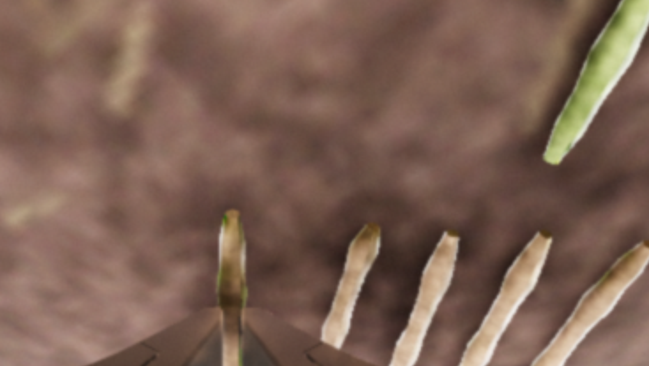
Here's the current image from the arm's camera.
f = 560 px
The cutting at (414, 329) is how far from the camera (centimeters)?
14.5 cm

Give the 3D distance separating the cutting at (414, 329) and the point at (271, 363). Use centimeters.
7.4 cm

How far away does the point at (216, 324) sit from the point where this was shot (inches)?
4.0 in

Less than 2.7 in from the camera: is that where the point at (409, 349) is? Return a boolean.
false

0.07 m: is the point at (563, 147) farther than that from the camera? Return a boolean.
true

